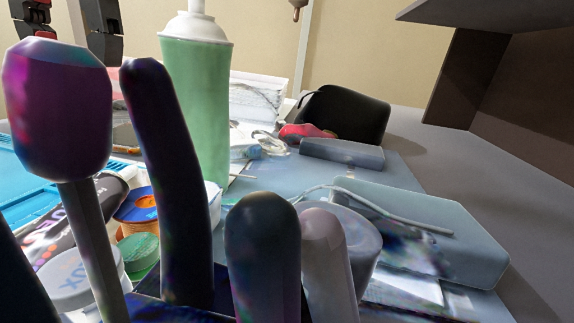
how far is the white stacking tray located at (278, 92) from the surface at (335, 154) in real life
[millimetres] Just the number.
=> 221
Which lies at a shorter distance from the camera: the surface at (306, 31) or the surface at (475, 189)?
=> surface at (475, 189)
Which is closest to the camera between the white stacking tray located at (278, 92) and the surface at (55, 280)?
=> surface at (55, 280)
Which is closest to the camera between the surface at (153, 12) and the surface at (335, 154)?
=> surface at (335, 154)
